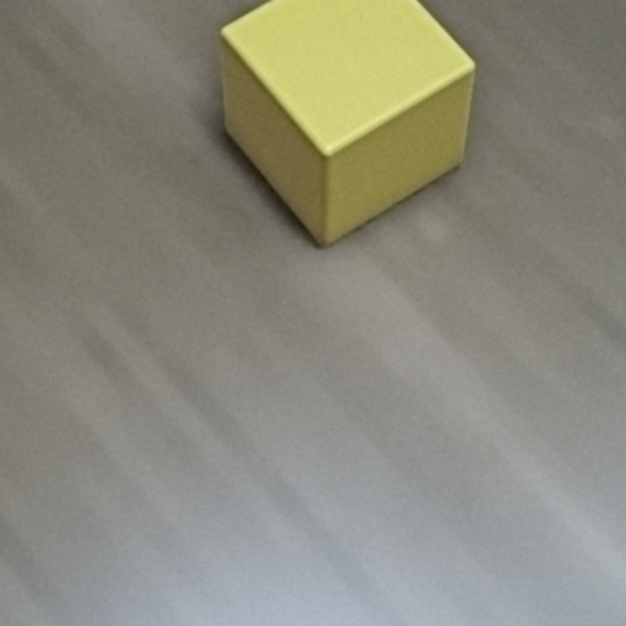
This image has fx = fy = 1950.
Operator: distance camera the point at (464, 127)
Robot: 296 mm.
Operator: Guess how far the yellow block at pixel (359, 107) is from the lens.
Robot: 279 mm.
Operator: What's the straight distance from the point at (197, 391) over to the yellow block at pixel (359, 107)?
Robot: 48 mm.
